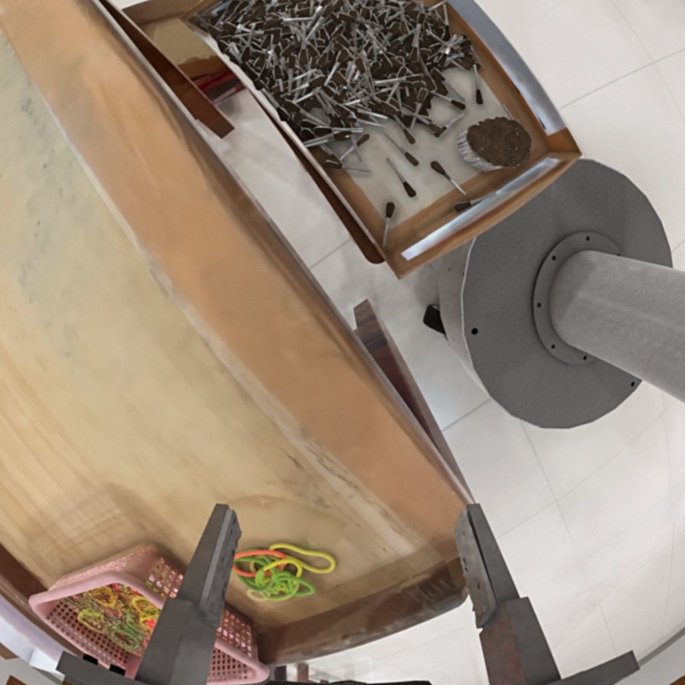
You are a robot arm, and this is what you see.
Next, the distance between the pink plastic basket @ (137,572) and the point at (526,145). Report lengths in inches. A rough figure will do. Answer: about 18 inches
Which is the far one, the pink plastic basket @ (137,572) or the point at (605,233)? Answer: the point at (605,233)
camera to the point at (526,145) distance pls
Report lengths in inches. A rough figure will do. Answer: about 10 inches
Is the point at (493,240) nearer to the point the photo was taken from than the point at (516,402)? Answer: yes
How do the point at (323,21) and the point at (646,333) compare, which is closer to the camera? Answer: the point at (323,21)
